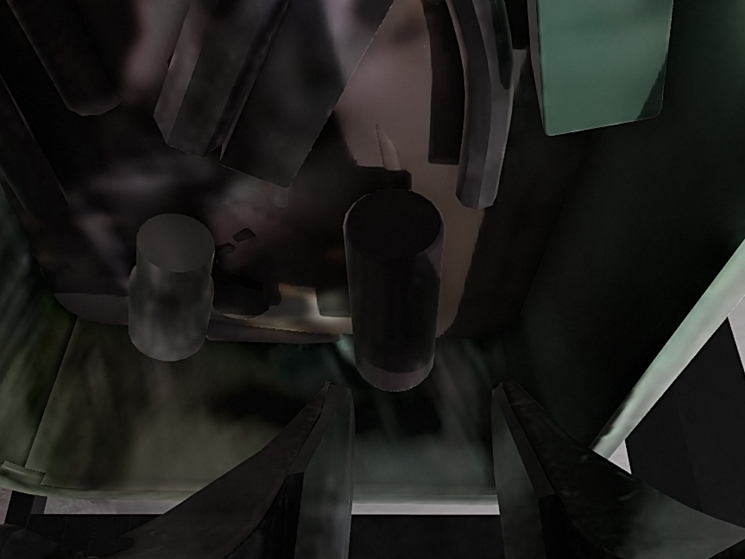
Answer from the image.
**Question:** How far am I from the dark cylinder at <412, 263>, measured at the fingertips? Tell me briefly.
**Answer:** approx 28 millimetres

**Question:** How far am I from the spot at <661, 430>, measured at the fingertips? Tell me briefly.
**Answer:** approx 210 millimetres

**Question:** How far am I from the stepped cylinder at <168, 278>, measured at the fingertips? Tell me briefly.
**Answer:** approx 50 millimetres

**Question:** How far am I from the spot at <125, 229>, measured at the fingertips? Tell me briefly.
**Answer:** approx 65 millimetres

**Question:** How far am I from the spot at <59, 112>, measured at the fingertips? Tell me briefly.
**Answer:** approx 77 millimetres

